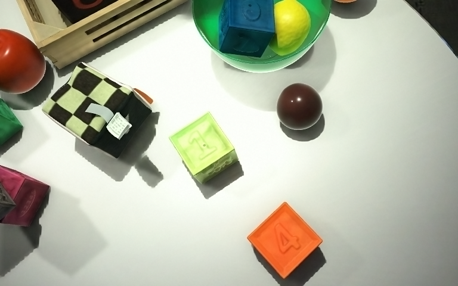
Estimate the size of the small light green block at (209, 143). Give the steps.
Real size ≈ 5.3 cm
Edge pixels: (183, 161), (224, 134)
Size in the image = √((224 - 183)² + (161 - 134)²) = 49 px
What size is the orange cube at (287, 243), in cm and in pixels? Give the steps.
Real size ≈ 5.4 cm
Edge pixels: (265, 219), (303, 260)
Size in the image = √((303 - 265)² + (260 - 219)²) = 56 px
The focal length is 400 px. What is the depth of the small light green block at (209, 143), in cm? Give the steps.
Distance = focal length · real size / size in the image = 400 · 5.3 / 49 = 43.3 cm
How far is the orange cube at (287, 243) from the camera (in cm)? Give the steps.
Distance = focal length · real size / size in the image = 400 · 5.4 / 56 = 38.6 cm
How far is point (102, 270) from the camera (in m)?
0.462
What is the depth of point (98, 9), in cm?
54.2
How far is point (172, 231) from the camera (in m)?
0.465
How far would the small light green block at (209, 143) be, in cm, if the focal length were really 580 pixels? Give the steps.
Distance = focal length · real size / size in the image = 580 · 5.3 / 49 = 62.7 cm
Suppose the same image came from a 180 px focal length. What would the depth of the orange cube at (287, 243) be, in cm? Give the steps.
Distance = focal length · real size / size in the image = 180 · 5.4 / 56 = 17.4 cm
